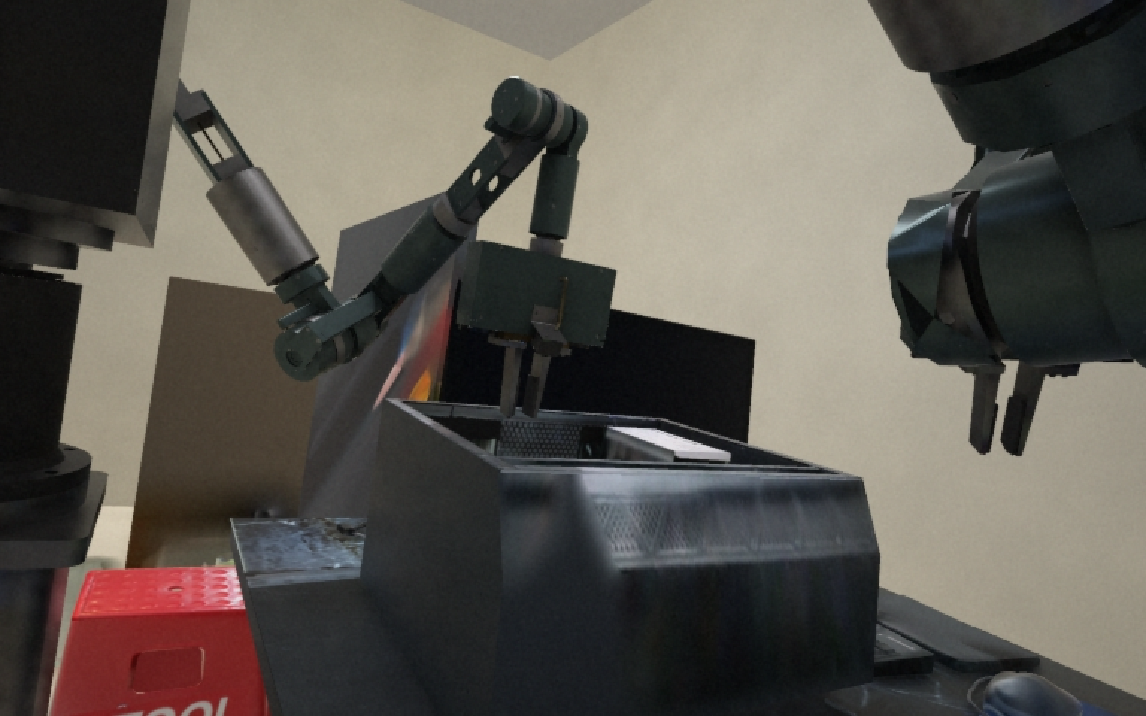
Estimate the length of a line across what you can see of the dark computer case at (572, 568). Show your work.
Real size: about 47.2 cm
Endpoints: (362, 553), (878, 590)
Size in the image = sqrt((878 - 362)^2 + (590 - 553)^2) = 517 px
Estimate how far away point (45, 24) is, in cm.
25.7
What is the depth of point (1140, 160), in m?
0.153
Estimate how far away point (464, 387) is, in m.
1.072
